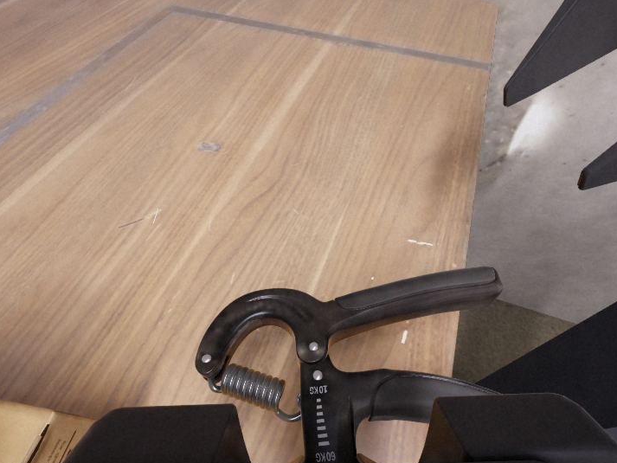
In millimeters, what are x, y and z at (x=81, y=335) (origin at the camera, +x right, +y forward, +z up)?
(-159, 241, -73)

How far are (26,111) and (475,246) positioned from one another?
1069mm

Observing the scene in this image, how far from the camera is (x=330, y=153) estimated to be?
0.357 meters

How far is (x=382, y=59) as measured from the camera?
0.471 m

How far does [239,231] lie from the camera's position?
0.296 metres

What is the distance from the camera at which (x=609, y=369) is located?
382mm

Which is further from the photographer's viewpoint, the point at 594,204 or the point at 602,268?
the point at 602,268

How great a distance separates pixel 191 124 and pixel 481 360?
1.109m

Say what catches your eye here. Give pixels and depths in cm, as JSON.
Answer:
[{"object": "black hand grip trainer", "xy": [311, 327], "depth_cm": 16.0}]

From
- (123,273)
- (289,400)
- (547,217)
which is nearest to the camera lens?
(289,400)

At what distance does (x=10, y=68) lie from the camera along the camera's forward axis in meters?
0.447

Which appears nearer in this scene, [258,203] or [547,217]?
[258,203]

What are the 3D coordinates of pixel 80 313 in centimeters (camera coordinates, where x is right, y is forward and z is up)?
(-16.6, 25.0, -6.0)

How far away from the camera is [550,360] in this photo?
0.496 meters

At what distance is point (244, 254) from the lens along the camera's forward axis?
282 mm

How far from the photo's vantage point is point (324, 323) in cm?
16.1

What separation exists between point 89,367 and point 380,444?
7.68 inches

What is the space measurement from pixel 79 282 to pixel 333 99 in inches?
12.59
